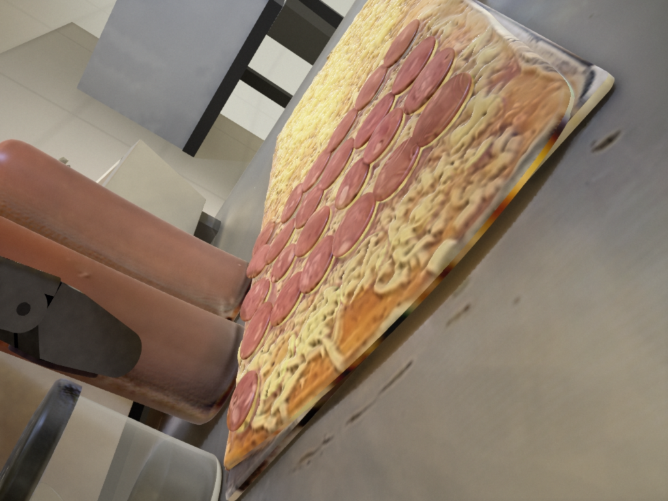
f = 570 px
From where the picture was taken, the ham slice at (x=246, y=384) is about 11.6 in away.
In the depth comparison of the surface at (x=412, y=192) and the surface at (x=235, y=460), the closer one is the surface at (x=412, y=192).
The distance from the camera to the surface at (x=378, y=214) is 10.4 in.
